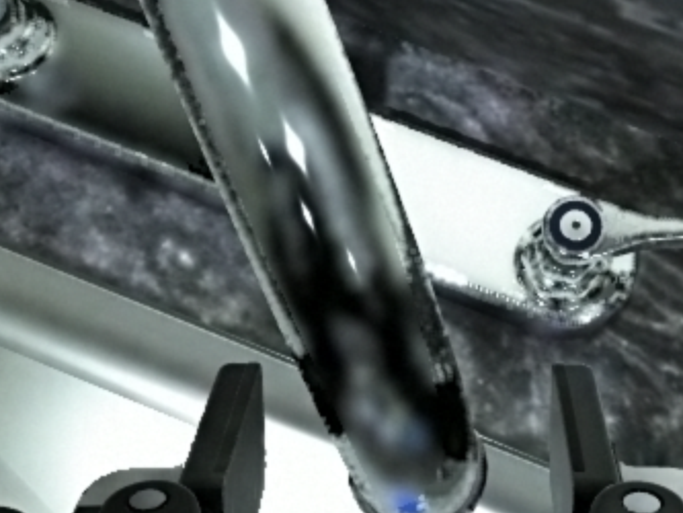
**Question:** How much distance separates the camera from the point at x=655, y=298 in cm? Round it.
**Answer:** 42 cm

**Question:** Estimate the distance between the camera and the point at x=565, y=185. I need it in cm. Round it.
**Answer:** 41 cm

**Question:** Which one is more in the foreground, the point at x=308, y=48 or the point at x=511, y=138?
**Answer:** the point at x=308, y=48

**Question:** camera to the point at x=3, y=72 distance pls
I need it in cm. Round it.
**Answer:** 43 cm

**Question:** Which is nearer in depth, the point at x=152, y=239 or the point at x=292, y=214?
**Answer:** the point at x=292, y=214

